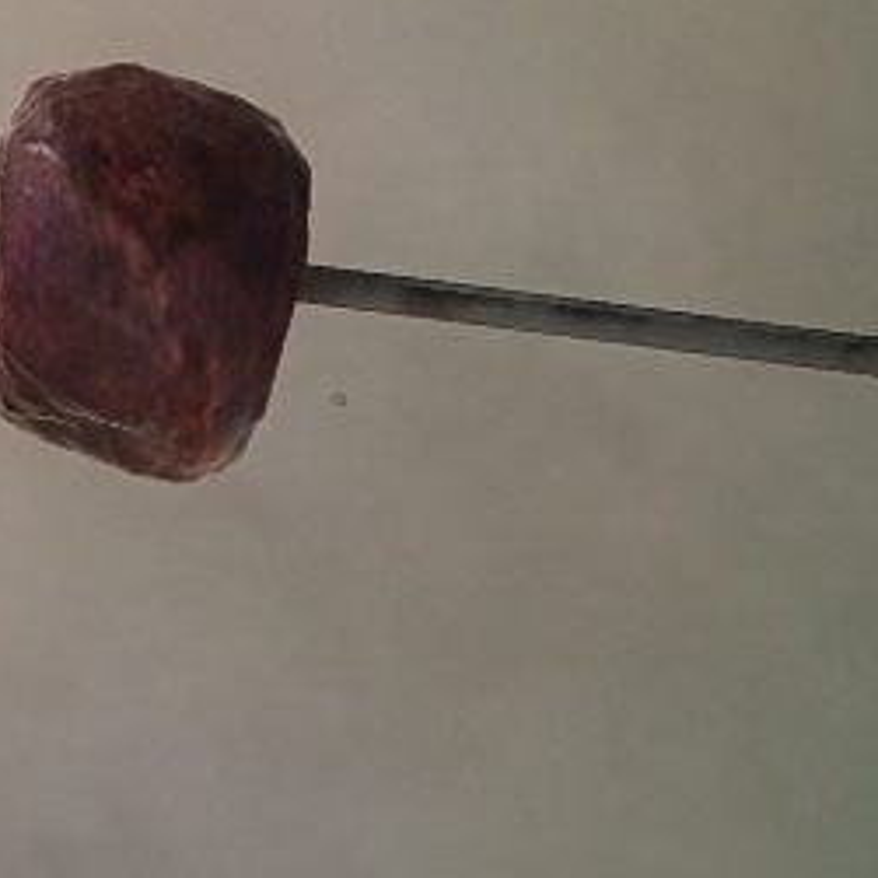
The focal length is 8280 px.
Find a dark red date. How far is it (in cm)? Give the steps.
Location: (99, 243)
Edge pixels: (77, 454), (183, 77)
Apparent size = √((183 − 77)² + (454 − 77)²) = 392 px
Real size ≈ 2.7 cm
Depth = focal length × real size ÷ apparent size = 8280 × 2.7 ÷ 392 = 57.0 cm
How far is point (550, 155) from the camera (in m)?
0.684
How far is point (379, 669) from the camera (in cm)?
67.1
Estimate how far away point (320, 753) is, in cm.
66.9
